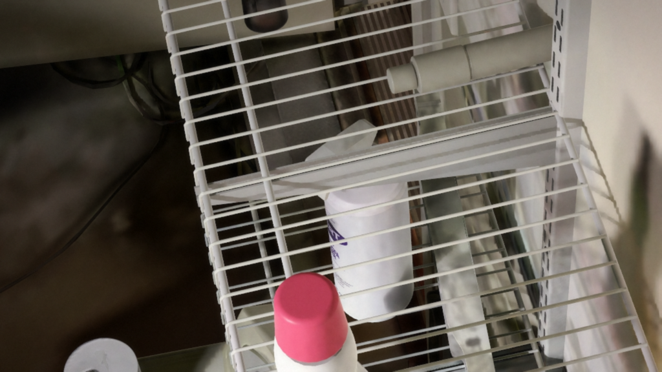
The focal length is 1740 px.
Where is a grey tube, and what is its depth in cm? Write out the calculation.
Position in the image: (500, 57)
Opposite edges: (468, 44), (476, 78)
Apparent size = sqrt((476 - 468)^2 + (78 - 44)^2) = 35 px
Real size: about 2.9 cm
Depth = focal length * real size / apparent size = 1740 * 2.9 / 35 = 144.2 cm
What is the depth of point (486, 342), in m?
1.71
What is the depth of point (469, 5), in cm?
184.4
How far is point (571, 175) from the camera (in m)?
1.50
